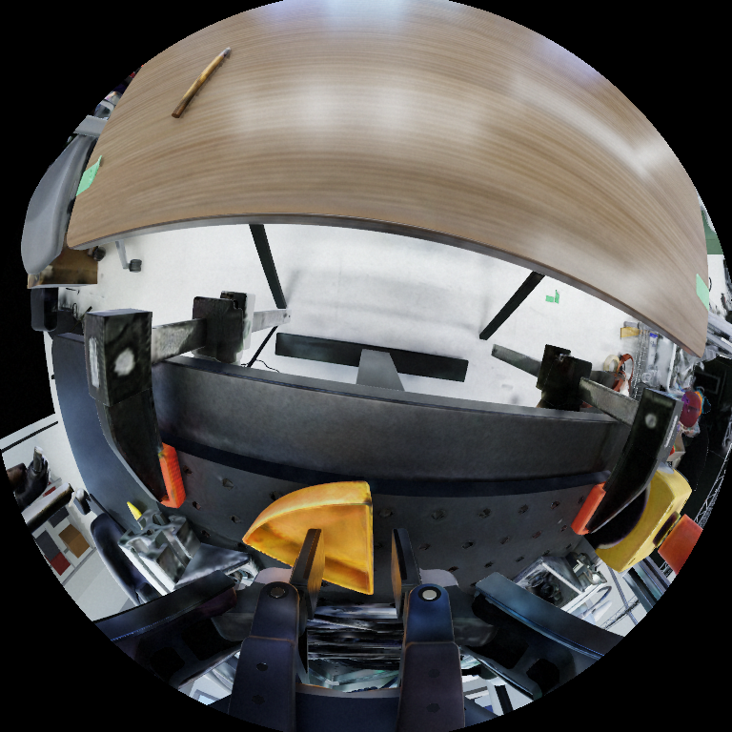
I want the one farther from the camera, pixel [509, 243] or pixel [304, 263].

Pixel [304, 263].

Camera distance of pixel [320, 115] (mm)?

About 81 mm.

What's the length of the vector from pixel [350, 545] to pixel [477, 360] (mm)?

About 813 mm.

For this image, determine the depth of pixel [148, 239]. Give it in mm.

About 720 mm.

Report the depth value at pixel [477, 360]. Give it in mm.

About 814 mm.

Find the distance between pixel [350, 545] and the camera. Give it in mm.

About 103 mm.

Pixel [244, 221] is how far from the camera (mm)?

About 102 mm.

